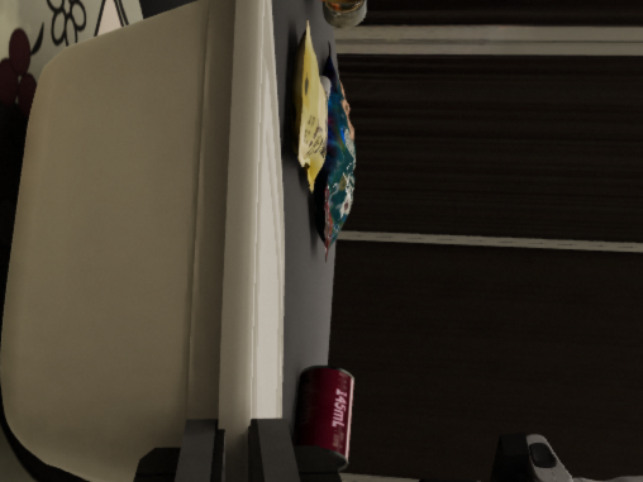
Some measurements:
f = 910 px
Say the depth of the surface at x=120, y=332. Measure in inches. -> 6.3 in.
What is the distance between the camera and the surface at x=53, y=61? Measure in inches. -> 7.5 in.
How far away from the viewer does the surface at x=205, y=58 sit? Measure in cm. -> 17.5 cm.
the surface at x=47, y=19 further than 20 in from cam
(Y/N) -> N.
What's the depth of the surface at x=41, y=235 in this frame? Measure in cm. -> 17.1 cm.
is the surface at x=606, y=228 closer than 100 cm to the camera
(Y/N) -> N.
